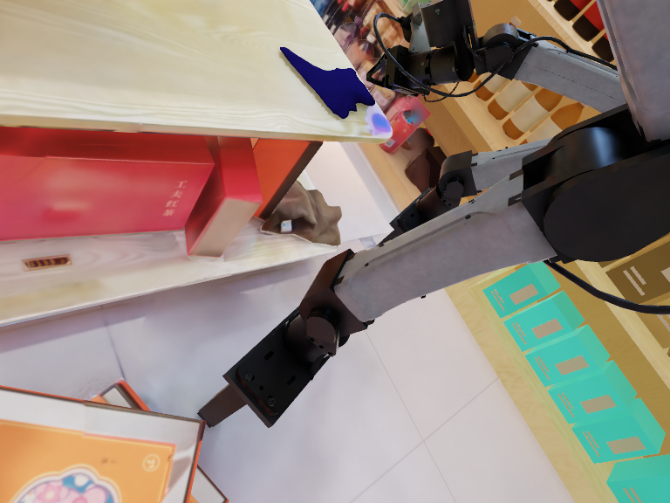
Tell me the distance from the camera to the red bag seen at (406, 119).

~1.474 meters

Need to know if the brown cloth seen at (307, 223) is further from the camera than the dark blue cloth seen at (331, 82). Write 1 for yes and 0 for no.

1

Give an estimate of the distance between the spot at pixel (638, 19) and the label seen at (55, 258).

~0.786 meters

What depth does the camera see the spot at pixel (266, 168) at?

~0.848 meters

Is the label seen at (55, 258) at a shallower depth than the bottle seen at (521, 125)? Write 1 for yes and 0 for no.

1

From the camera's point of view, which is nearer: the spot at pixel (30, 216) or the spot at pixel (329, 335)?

the spot at pixel (329, 335)

